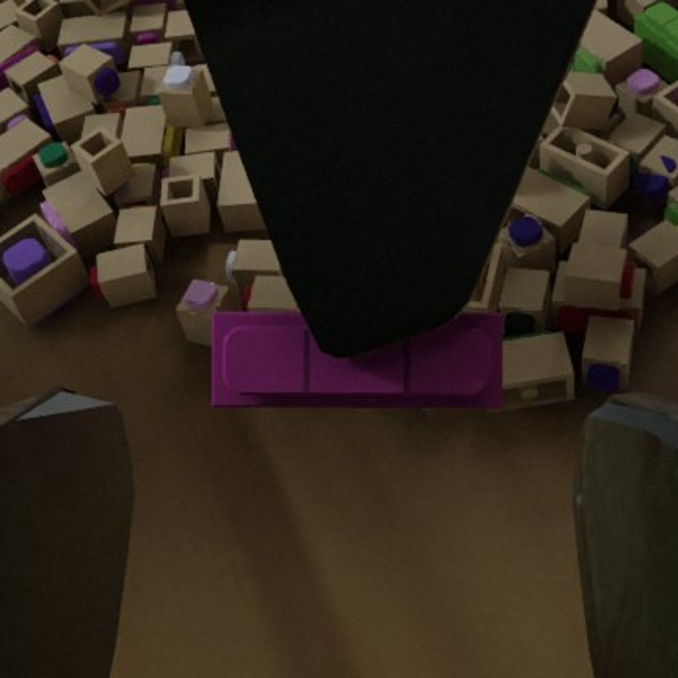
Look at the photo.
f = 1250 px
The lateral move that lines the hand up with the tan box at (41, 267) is 6.2 centimeters to the left.
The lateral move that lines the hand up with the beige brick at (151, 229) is 4.1 centimeters to the left.
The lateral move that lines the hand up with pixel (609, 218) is 4.9 centimeters to the right.
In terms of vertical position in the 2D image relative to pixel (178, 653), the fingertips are further up.
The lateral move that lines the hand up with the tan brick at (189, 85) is 3.4 centimeters to the left.
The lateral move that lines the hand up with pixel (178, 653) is 2.8 centimeters to the left.
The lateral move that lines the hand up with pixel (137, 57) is 5.0 centimeters to the left.
